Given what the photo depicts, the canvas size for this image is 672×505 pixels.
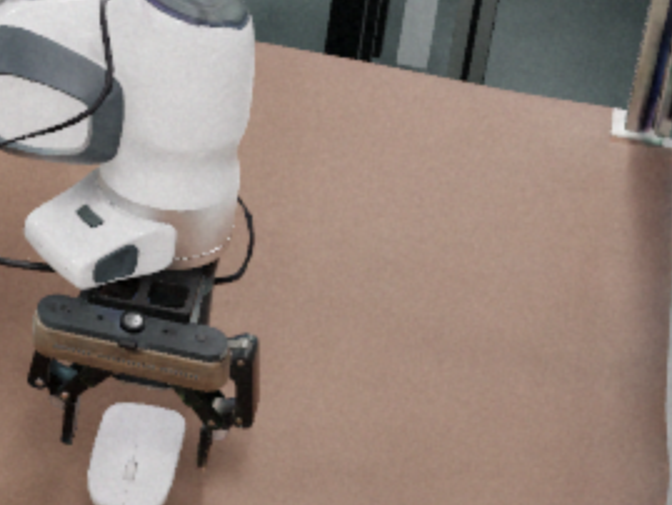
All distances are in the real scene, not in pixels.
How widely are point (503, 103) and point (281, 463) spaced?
577 mm

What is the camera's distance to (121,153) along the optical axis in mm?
1281

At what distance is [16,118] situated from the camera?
4.148ft

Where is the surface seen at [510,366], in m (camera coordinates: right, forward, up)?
(0.130, 1.621, -0.085)

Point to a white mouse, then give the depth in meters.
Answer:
(133,461), 1.434 meters

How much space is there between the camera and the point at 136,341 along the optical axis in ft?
4.220

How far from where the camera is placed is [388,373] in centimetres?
159.3

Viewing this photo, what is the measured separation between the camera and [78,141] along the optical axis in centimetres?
126.3

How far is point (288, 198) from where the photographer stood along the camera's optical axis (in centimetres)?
177.7

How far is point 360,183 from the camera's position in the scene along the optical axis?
1811mm

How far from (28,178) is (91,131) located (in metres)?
0.507

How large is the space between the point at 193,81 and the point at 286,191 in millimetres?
547

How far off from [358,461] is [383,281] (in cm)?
22.7

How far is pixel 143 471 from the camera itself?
4.687 feet

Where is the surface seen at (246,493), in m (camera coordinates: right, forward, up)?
(-0.061, 1.459, -0.163)
